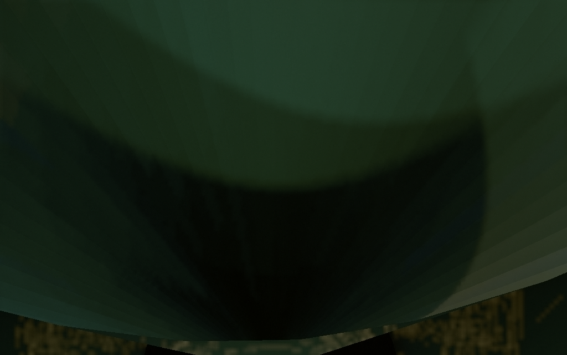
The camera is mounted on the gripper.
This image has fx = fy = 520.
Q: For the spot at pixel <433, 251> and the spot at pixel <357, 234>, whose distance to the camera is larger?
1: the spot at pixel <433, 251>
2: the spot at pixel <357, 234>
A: 2
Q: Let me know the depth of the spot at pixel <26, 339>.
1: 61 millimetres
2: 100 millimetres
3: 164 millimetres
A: 1
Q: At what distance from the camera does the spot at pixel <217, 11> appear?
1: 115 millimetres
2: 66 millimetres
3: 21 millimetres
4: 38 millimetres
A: 2
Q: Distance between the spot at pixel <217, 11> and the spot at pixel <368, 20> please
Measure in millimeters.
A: 19 millimetres
